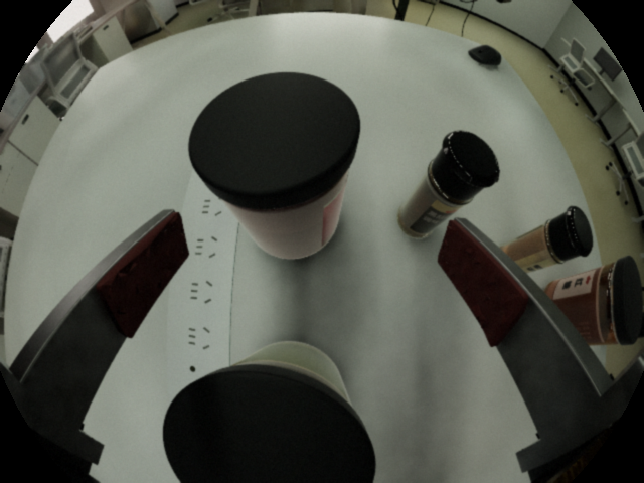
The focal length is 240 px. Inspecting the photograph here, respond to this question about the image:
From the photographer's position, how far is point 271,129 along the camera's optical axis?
0.098 meters

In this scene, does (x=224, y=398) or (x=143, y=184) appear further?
(x=143, y=184)

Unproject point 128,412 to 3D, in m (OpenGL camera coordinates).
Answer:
(-0.209, -0.184, -0.149)

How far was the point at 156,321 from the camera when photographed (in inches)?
7.22

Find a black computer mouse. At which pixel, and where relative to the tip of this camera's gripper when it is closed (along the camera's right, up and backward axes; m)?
(492, 57), offset (0.371, 0.396, -0.238)

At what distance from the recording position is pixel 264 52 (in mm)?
308

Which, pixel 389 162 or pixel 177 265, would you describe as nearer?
pixel 177 265

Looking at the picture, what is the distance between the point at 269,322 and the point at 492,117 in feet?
1.388

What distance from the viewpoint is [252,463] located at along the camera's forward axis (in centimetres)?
5.7

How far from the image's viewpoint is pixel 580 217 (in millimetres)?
105

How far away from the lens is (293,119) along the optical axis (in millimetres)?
100

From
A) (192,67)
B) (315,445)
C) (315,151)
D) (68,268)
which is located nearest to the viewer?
(315,445)

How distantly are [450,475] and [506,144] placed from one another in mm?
432

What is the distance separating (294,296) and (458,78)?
0.437m

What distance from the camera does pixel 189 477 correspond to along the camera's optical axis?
5.2 centimetres

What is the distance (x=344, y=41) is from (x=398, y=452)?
1.900 feet

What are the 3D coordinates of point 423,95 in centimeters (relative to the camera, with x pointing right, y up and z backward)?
(14.6, 21.1, -27.9)

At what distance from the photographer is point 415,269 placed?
204 mm
